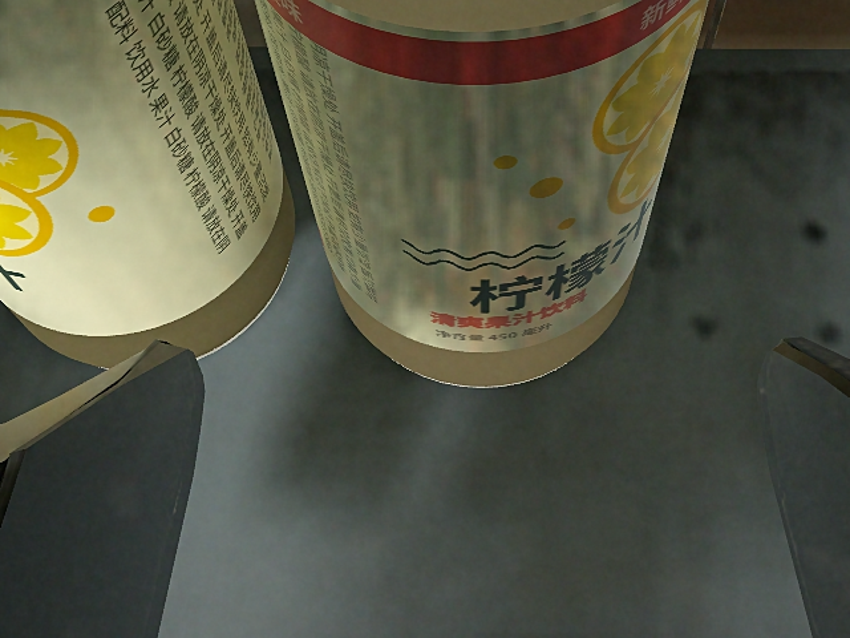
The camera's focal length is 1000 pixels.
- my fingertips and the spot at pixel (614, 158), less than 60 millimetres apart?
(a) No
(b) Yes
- b
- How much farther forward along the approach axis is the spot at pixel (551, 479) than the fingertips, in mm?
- 12 millimetres
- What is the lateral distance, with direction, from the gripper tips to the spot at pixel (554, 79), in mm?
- Right by 9 millimetres
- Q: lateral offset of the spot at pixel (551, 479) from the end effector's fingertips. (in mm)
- Right by 19 millimetres
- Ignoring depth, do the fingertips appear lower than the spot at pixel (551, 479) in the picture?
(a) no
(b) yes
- a
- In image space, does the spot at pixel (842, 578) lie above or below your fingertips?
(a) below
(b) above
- a
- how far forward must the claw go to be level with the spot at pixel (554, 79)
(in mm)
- 10 millimetres
